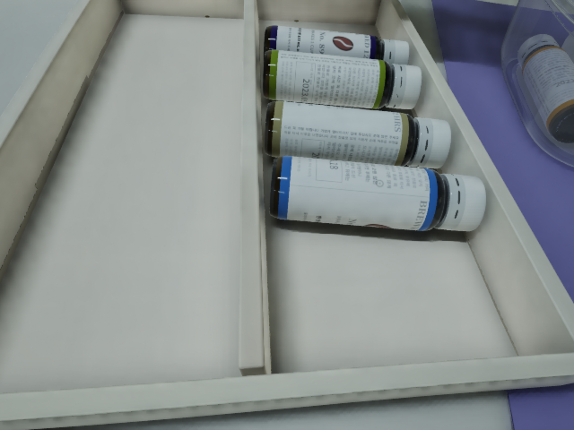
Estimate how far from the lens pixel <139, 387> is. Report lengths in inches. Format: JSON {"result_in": 3.4}
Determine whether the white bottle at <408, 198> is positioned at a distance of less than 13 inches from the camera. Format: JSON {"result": true}
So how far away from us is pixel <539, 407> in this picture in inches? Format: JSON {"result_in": 4.4}
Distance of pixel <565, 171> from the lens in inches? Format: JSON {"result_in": 7.2}
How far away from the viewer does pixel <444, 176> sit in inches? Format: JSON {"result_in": 5.6}
